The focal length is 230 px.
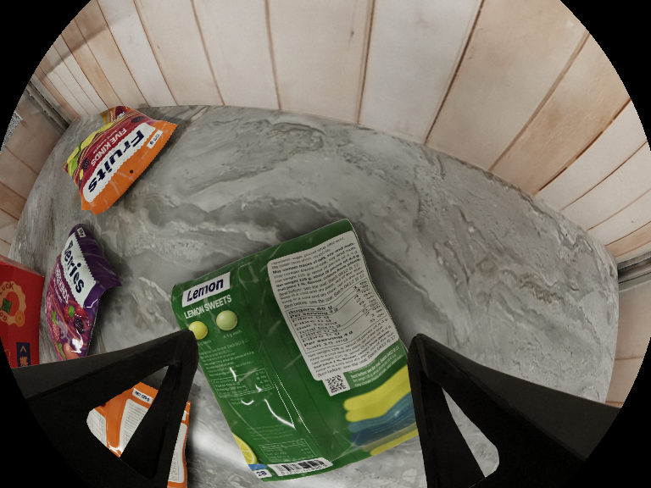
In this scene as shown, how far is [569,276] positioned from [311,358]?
0.26 meters

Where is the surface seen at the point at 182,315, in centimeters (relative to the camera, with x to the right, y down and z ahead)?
(-8.6, 4.3, 11.8)

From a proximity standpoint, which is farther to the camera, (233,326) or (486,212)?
(486,212)

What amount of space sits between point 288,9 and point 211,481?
1.167ft

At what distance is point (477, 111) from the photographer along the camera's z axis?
13.4cm

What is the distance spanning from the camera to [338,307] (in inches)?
4.80

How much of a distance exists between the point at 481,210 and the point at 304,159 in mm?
154

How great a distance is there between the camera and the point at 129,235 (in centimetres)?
16.0

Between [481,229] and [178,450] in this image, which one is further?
[481,229]

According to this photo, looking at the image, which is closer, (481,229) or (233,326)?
(233,326)

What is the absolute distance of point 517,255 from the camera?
0.501 feet

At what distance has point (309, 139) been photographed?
0.19 meters

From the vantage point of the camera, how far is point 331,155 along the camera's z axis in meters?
0.18

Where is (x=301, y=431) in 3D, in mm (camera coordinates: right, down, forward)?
(-13, 99, 94)

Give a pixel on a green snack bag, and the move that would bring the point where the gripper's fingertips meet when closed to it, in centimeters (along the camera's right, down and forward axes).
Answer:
[307,329], offset (0.1, 0.3, 3.3)

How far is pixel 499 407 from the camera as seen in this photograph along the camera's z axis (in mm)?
27

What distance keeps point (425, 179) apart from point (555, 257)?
16.3 cm

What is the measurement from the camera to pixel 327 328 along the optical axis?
0.380 feet
